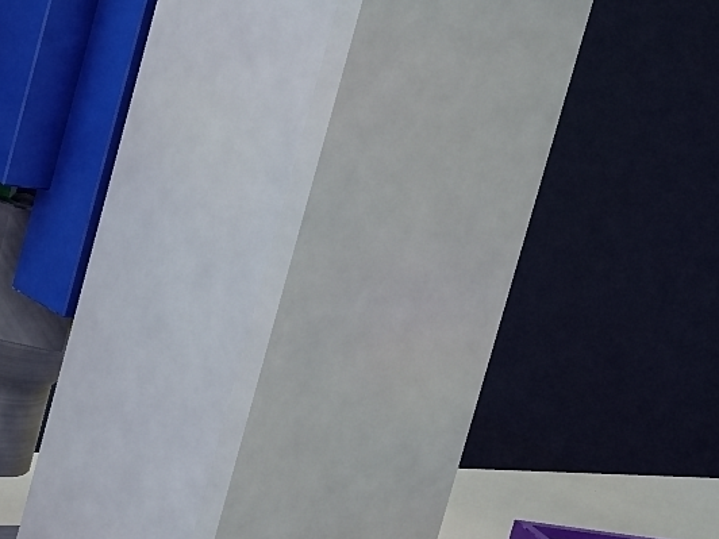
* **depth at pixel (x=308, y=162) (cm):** 41
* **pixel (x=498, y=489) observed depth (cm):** 88
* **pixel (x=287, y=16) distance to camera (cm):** 41
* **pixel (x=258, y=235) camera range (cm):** 41
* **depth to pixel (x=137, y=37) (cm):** 43
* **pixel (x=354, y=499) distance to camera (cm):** 43
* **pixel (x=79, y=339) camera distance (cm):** 44
